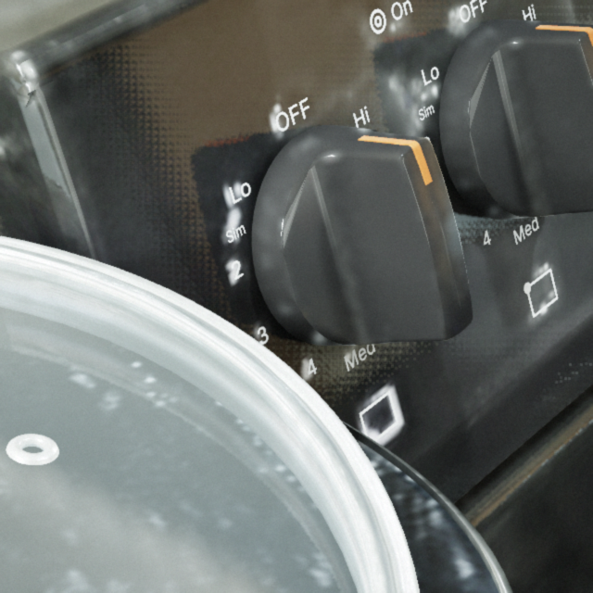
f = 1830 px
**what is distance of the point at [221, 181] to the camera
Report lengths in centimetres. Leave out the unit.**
42.1

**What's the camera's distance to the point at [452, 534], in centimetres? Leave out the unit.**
31.4

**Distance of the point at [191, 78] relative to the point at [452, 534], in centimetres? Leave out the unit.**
14.2

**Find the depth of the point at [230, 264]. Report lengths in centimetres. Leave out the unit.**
42.5

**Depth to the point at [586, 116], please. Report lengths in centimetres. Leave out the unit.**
46.9

